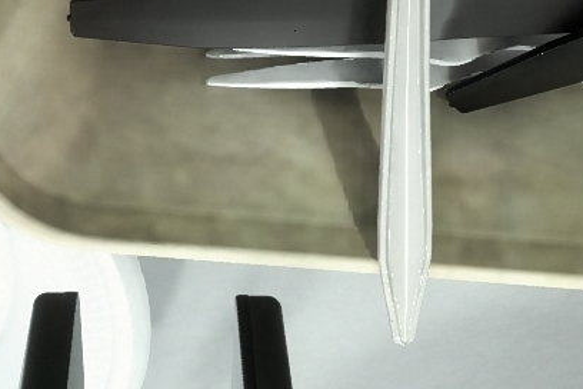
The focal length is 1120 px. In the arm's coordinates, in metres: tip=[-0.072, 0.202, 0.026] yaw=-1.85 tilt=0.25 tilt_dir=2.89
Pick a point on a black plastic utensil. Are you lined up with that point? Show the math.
Black plastic utensil: at (313, 25)
Where the gripper would land: (159, 1)
Error right in the image ≈ 0.029 m
Error up in the image ≈ 0.009 m (measured parallel to the ground, though from here the point appears below the landing spot)
Image right, in the arm's axes = (cos(yaw), sin(yaw)) = (cos(-1.85), sin(-1.85)) = (-0.276, -0.961)
Image up, in the arm's axes = (-sin(yaw), cos(yaw)) = (0.961, -0.276)
Move = error right × image right + error up × image up = 0.029 × (-0.276, -0.961) + 0.009 × (0.961, -0.276) = (0.001, -0.030) m
Goal = tip + move = (-0.072, 0.202) + (0.001, -0.030) = (-0.071, 0.172) m
Length of the move = √(0.001² + (-0.030)²) = 0.030 m
Lined up (within 0.02 m)? 0.030 ≥ 0.02, so no
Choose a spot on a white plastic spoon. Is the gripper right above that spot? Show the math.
White plastic spoon: at (397, 180)
Where the gripper would land: (159, 1)
Error right in the image ≈ 0.045 m
Error up in the image ≈ -0.010 m
Image right, in the arm's axes = (cos(yaw), sin(yaw)) = (cos(-1.85), sin(-1.85)) = (-0.276, -0.961)
Image up, in the arm's axes = (-sin(yaw), cos(yaw)) = (0.961, -0.276)
Move = error right × image right + error up × image up = 0.045 × (-0.276, -0.961) + (-0.010) × (0.961, -0.276) = (-0.022, -0.040) m
Goal = tip + move = (-0.072, 0.202) + (-0.022, -0.040) = (-0.094, 0.162) m
Length of the move = √((-0.022)² + (-0.040)²) = 0.046 m
Lined up (within 0.02 m)? 0.046 ≥ 0.02, so no
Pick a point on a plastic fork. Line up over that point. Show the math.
Plastic fork: at (336, 75)
Where the gripper would land: (159, 1)
Error right in the image ≈ 0.034 m
Error up in the image ≈ -0.004 m
Image right, in the arm's axes = (cos(yaw), sin(yaw)) = (cos(-1.85), sin(-1.85)) = (-0.276, -0.961)
Image up, in the arm's axes = (-sin(yaw), cos(yaw)) = (0.961, -0.276)
Move = error right × image right + error up × image up = 0.034 × (-0.276, -0.961) + (-0.004) × (0.961, -0.276) = (-0.013, -0.032) m
Goal = tip + move = (-0.072, 0.202) + (-0.013, -0.032) = (-0.085, 0.170) m
Length of the move = √((-0.013)² + (-0.032)²) = 0.035 m
Already lined up (within 0.02 m)? 0.035 ≥ 0.02, so no
